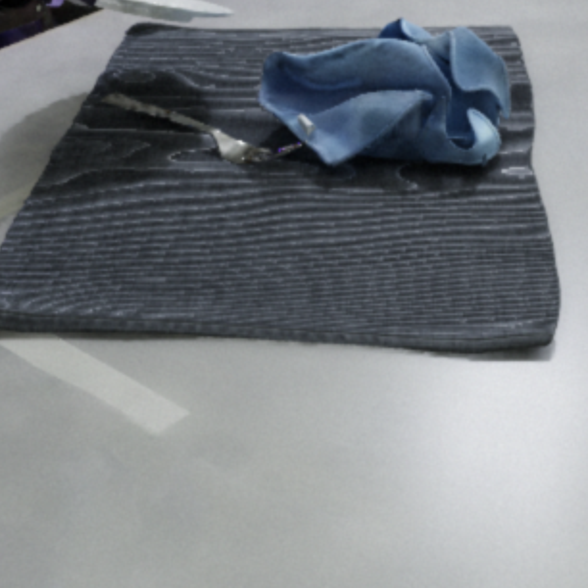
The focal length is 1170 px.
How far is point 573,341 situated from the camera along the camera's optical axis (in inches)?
24.41

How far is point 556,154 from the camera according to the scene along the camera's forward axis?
780 millimetres

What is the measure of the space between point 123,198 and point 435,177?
0.659 ft

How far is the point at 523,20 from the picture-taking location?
966 millimetres

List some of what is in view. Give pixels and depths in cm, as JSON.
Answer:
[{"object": "blue cloth napkin", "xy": [366, 102], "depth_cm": 76.3}, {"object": "fork", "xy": [246, 158], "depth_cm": 78.0}, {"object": "white plate", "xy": [193, 6], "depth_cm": 87.6}]

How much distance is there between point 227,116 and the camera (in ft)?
2.76

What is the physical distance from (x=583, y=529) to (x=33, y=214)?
0.40 meters

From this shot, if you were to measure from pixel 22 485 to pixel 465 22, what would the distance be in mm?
592

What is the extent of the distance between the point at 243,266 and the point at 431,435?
0.562 ft

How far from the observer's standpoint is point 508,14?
38.49 inches

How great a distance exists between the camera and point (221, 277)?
67.4 cm

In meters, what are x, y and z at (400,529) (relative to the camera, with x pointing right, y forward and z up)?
(0.045, 0.518, -0.101)

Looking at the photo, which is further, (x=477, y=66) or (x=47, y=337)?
(x=477, y=66)

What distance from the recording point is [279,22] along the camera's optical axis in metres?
0.99

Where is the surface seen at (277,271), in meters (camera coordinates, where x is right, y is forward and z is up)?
(-0.010, 0.676, 0.013)

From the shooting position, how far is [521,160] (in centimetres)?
77.1
